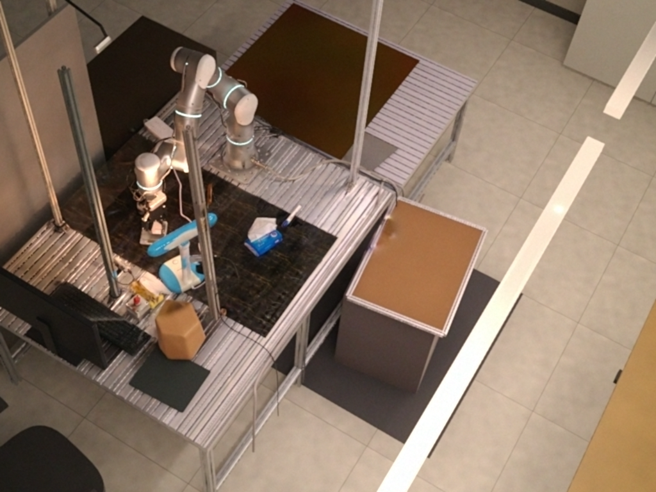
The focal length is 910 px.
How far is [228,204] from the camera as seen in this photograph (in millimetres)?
4152

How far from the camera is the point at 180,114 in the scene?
362.2 centimetres

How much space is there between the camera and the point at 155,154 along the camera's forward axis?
12.066ft

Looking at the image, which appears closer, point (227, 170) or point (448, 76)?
point (227, 170)

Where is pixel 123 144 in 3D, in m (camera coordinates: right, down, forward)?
(-0.988, -0.492, 4.414)

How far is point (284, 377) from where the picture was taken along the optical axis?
449.8 cm

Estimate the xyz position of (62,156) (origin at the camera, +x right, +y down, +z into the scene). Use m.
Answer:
(-1.196, -0.403, 4.108)

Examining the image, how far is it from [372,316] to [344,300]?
0.144m

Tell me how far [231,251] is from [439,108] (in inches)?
56.91

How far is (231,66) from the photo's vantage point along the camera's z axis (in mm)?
4806

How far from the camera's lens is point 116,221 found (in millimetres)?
4056

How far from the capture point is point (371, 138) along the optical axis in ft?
14.989

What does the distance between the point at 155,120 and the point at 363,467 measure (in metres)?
1.918

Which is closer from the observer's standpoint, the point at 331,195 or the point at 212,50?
the point at 331,195

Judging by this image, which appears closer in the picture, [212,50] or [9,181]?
[9,181]

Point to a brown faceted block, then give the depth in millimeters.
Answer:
(170,330), 3563 millimeters

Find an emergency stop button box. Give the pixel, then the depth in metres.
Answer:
(140, 309), 3.720 metres

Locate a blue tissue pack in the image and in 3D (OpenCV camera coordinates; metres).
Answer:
(261, 236), at (-0.293, -0.041, 3.995)

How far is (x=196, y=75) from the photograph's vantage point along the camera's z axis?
11.710ft

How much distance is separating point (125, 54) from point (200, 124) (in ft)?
2.240
